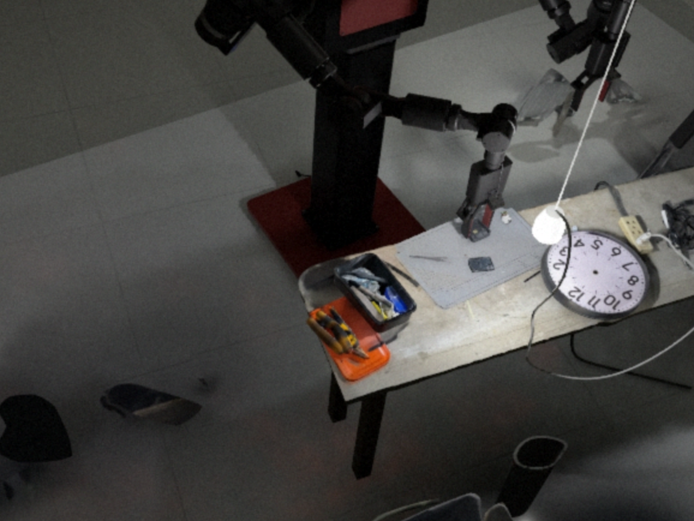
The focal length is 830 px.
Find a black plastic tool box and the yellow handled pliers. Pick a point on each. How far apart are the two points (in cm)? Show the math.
Black plastic tool box: at (359, 261), depth ≈ 194.7 cm
Yellow handled pliers: at (343, 337), depth ≈ 181.2 cm
Gap in the image plane ≈ 16.9 cm
Depth gap = 194.7 - 181.2 = 13.5 cm
Total distance = sqrt(gap in the image plane^2 + depth gap^2) = sqrt(16.9^2 + 13.5^2) = 21.6 cm
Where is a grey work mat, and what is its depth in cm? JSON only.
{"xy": [513, 259], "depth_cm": 204.1}
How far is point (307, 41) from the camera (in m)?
1.746
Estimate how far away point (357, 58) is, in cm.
215.4
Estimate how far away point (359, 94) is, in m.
1.772
